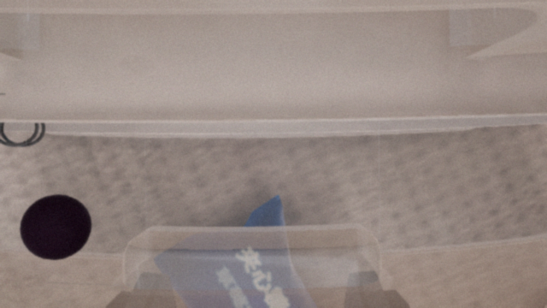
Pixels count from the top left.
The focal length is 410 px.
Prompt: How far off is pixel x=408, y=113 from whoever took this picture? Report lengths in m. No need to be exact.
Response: 0.07 m.

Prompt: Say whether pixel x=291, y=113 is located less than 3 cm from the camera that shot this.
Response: Nope.

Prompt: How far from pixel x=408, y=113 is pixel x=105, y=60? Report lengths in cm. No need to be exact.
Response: 5 cm.

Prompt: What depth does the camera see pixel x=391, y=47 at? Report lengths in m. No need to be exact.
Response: 0.07 m.

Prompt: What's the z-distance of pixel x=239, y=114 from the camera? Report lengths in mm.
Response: 65 mm.

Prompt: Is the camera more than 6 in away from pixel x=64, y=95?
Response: Nope.

